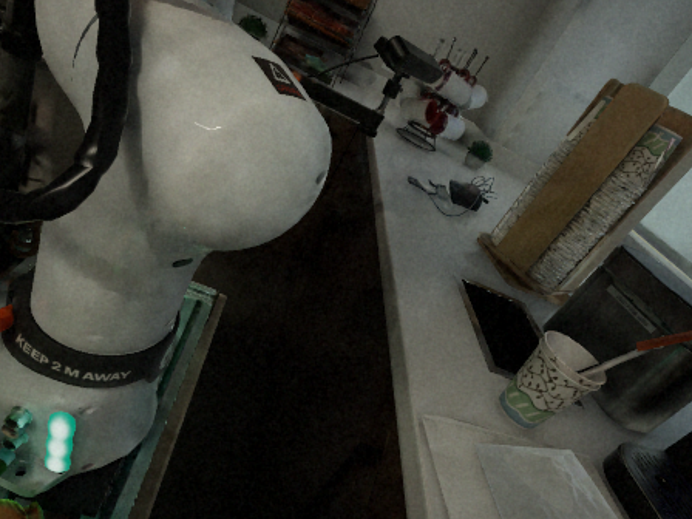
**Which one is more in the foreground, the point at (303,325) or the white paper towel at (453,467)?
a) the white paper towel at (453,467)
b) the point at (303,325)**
a

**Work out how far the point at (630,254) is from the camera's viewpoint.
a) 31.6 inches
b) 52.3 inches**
a

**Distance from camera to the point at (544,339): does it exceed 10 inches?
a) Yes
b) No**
a

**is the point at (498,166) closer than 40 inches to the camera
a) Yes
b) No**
b

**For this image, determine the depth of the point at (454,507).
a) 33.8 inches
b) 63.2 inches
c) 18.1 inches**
c

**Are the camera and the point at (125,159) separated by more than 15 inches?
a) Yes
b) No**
b

